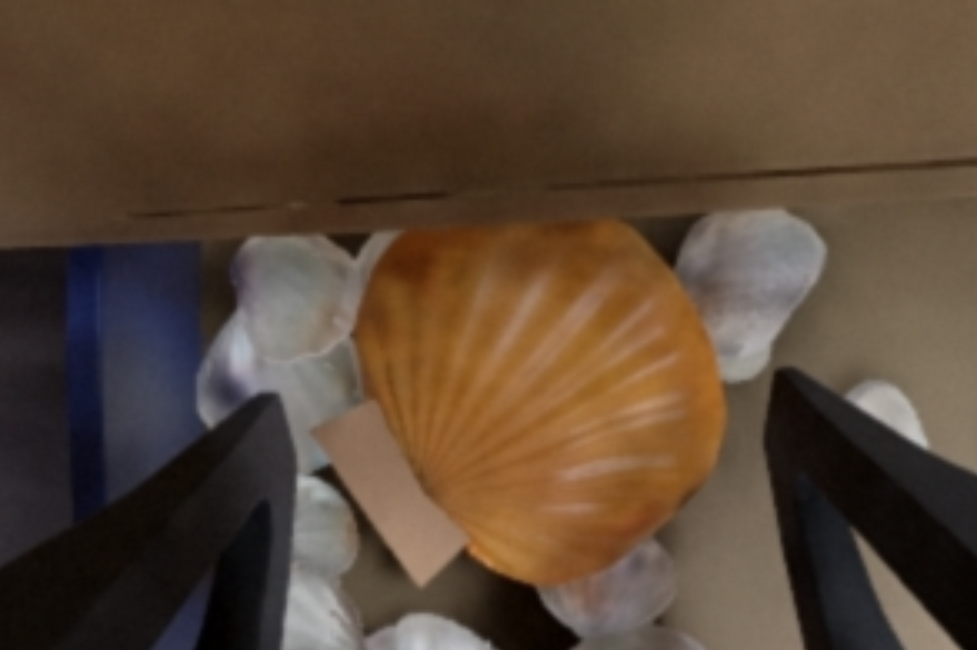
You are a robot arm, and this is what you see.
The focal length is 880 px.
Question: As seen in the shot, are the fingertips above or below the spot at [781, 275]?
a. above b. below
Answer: b

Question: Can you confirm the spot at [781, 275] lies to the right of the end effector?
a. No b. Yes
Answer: b

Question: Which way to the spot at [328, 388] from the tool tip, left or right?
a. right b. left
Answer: b

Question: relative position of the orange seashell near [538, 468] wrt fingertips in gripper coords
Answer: Right 0.1 inches, down 0.6 inches, forward 0.2 inches.

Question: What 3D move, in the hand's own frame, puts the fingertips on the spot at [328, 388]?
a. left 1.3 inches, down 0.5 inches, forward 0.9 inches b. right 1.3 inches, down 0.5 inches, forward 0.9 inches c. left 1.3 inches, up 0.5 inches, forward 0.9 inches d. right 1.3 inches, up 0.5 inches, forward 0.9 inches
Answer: a

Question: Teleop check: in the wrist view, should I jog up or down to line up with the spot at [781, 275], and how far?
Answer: Up 0.2 inches.

